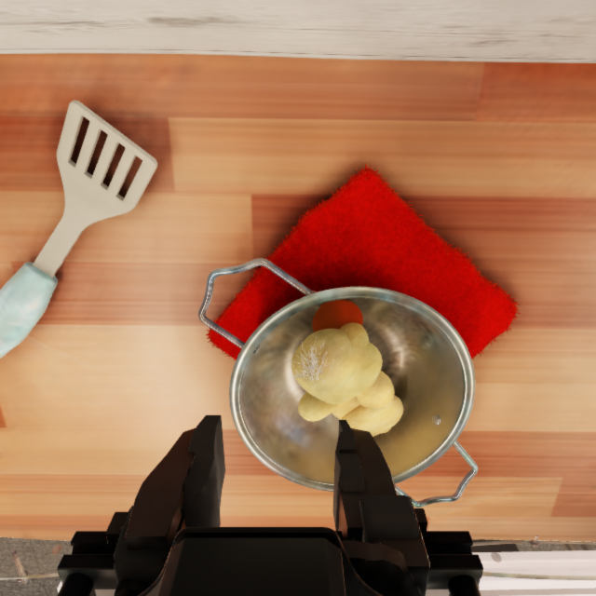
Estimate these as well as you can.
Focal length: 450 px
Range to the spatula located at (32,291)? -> 7.3 in
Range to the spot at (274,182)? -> 7.1 in
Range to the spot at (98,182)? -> 6.8 in
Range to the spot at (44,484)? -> 9.5 in
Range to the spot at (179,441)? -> 5.2 in
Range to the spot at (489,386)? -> 8.6 in
